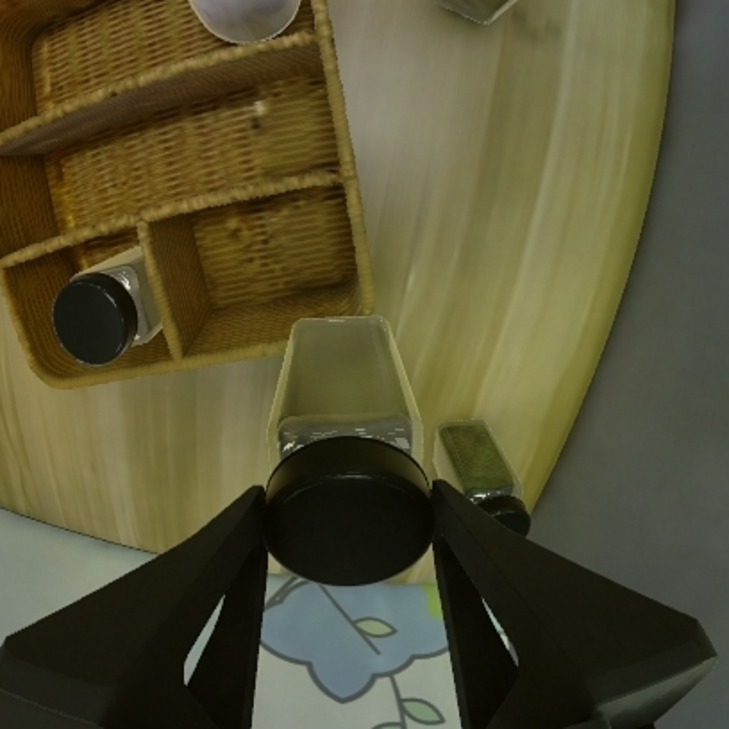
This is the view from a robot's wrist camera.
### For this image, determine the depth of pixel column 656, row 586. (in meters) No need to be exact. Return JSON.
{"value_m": 0.23}

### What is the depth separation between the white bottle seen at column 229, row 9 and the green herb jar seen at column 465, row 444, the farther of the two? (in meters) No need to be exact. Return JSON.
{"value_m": 0.15}

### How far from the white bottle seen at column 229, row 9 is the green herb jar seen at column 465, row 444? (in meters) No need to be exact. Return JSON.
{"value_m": 0.30}

